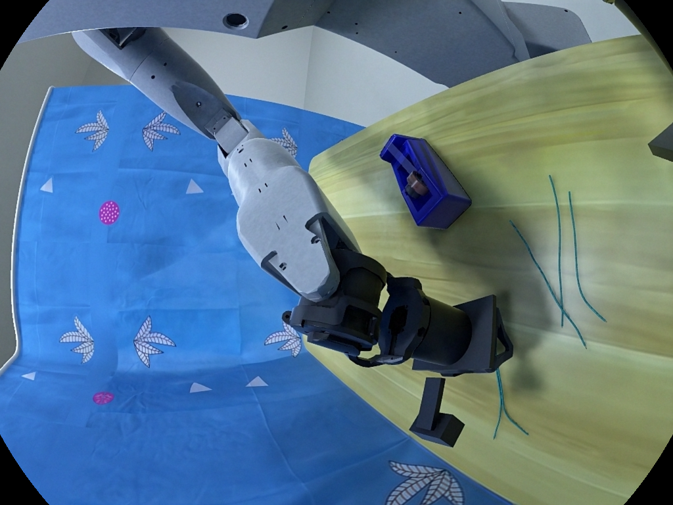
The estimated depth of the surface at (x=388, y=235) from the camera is 0.469 m.
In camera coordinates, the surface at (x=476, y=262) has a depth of 0.311 m.
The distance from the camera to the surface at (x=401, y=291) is 0.225 m.
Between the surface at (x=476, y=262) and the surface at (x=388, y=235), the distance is 0.187 m.
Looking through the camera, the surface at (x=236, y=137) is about 0.437 m away.
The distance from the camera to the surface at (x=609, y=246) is 0.159 m.
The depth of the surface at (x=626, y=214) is 0.140 m.
